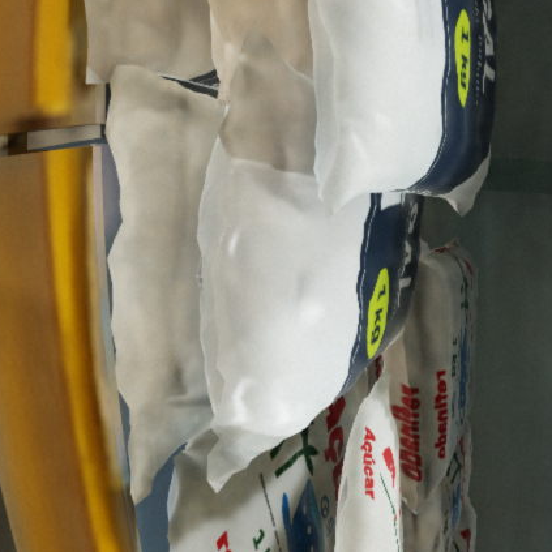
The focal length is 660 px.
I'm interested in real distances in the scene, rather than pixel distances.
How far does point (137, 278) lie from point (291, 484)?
5.15 inches

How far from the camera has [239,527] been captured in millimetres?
243

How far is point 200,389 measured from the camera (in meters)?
0.232

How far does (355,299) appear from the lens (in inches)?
8.82

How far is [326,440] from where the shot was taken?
333mm

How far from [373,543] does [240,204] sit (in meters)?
0.105

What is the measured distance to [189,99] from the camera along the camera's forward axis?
22.3 centimetres

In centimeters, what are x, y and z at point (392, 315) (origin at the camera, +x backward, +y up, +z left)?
(-28.9, -1.7, -5.2)

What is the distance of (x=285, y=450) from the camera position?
29.0 cm

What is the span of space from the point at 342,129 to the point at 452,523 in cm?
41.7

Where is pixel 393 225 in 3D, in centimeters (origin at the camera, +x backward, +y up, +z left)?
(-25.7, 2.1, -4.6)

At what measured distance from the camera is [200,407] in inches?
9.26

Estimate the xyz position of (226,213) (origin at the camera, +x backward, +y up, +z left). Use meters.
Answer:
(-0.187, 0.018, 0.014)

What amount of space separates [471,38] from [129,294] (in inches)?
6.29

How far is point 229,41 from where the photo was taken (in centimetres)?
18.0

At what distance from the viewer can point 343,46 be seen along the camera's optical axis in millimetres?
173

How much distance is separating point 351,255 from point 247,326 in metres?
0.043

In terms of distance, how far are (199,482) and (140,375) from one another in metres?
0.043
